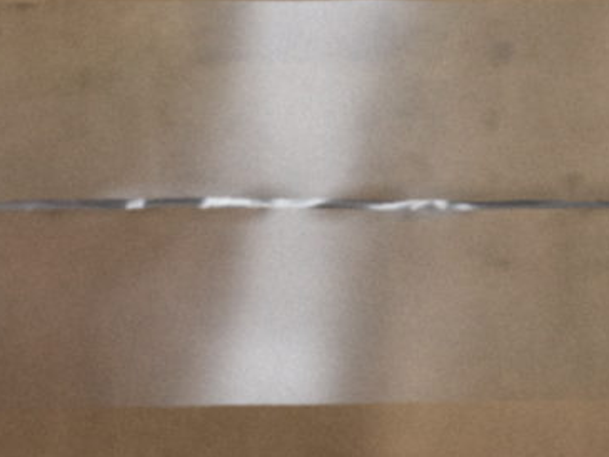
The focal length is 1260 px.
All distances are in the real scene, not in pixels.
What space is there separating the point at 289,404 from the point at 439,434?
1.6 centimetres

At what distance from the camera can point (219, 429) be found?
134 millimetres

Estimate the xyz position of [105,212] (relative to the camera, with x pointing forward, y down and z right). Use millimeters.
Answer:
(136, -2, -21)

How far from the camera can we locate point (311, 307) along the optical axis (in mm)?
136

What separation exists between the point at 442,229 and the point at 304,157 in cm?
1.7

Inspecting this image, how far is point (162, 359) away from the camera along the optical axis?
0.441ft

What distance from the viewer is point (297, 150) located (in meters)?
0.139

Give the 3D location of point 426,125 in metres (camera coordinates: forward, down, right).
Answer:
(0.141, -0.011, 0.013)

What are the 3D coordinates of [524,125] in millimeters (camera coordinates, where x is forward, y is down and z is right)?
(142, -11, 24)

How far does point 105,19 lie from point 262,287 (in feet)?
0.113

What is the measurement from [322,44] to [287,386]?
0.124 ft

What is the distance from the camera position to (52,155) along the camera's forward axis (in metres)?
0.137

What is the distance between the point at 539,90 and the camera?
14.2cm

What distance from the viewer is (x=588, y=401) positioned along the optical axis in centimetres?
13.8

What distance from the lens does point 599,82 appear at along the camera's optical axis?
143 millimetres

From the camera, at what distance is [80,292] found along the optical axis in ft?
0.440

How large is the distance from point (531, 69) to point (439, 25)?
1.1cm
